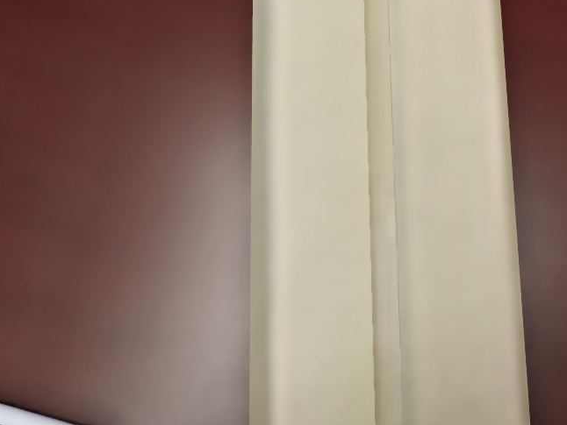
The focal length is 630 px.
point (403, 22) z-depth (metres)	0.131
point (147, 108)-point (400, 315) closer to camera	point (400, 315)
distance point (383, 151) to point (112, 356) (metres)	0.076
